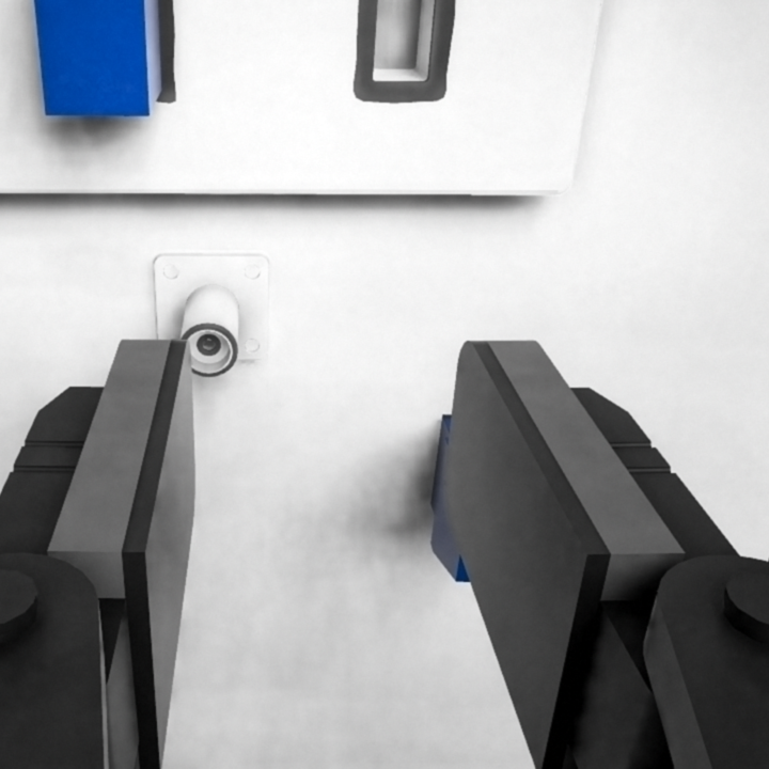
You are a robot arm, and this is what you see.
Q1. Determine the axial distance between the fingertips and pixel (167, 155).
A1. 45 millimetres

Q2. Is pixel (316, 220) still farther away than 80 millimetres along the line the tool tip is pointing? Yes or no?
A2. no

Q3. Should the jaws be shifted right to match up with pixel (225, 678)? Yes or no?
A3. no

Q4. In the wrist view, how should the gripper be shifted to sit in line with pixel (167, 155)?
A4. 19 millimetres left, 19 millimetres up

Q5. In gripper-forward terms, how far away is pixel (225, 678) from the tips?
A5. 54 millimetres

